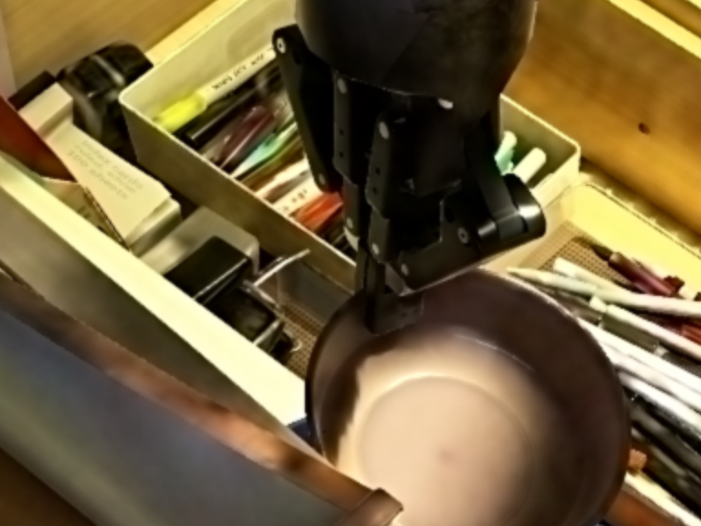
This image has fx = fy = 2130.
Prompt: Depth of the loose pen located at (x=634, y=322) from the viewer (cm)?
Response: around 116.4 cm

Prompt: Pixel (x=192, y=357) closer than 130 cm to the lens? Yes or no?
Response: yes

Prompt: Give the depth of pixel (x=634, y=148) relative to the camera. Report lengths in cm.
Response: around 126.0 cm

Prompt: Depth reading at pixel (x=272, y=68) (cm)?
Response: around 127.8 cm

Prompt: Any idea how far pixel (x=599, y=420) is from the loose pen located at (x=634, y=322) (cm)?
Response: around 41.3 cm

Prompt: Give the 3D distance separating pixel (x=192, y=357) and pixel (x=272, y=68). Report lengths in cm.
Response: around 70.8 cm

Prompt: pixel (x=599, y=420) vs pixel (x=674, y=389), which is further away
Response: pixel (x=674, y=389)

